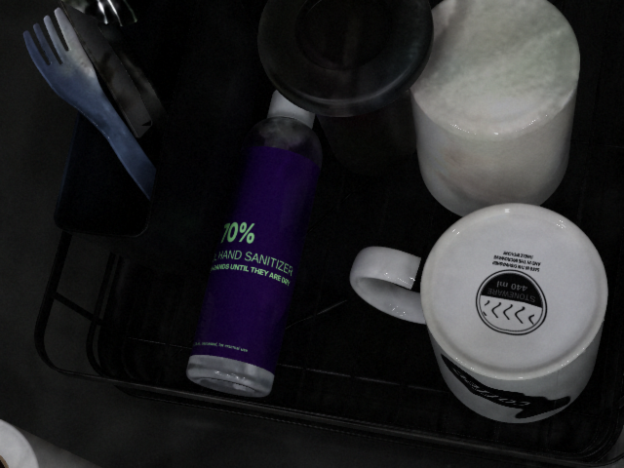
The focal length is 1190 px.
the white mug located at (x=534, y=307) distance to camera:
54.4 centimetres.
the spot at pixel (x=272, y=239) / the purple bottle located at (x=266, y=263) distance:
1.4 centimetres.
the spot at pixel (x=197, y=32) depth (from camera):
61.3 centimetres.
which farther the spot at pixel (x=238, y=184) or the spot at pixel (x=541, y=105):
The spot at pixel (x=238, y=184).
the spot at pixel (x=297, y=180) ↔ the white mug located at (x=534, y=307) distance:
16.9 centimetres.
